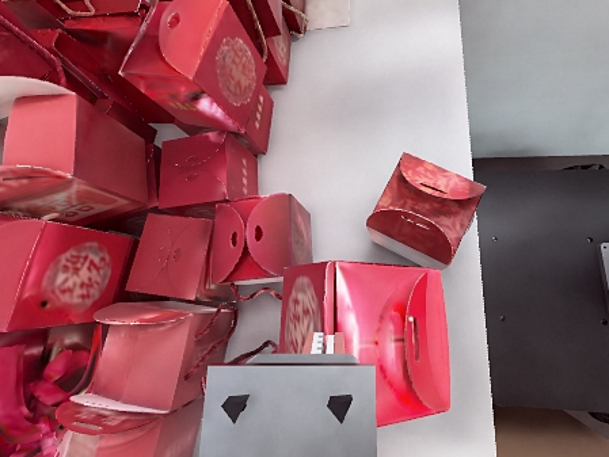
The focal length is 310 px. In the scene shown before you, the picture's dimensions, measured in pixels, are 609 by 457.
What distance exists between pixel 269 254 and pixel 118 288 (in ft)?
0.581

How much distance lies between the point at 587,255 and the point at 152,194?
90.3cm

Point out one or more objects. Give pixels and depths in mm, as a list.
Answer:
- red patterned gift box (444, 210): 298 mm

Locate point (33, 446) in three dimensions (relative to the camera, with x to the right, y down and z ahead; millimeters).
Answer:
(-235, 191, 331)

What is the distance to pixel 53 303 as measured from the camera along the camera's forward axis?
31.6cm

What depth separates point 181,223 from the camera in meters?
0.371

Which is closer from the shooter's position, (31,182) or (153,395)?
(31,182)

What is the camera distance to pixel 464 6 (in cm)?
49.6

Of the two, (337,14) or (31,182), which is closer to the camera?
(31,182)

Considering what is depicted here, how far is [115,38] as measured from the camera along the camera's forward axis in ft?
1.311

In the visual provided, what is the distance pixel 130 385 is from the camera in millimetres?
339

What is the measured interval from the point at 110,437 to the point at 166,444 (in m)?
0.055

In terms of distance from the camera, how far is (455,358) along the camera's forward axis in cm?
35.0

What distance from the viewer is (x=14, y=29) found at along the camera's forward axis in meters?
0.322

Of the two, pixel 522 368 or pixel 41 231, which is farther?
pixel 522 368

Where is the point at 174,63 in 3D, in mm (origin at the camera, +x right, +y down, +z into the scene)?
(-112, -150, 287)

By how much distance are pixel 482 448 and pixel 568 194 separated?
0.686 metres

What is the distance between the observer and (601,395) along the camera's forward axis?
61.9cm
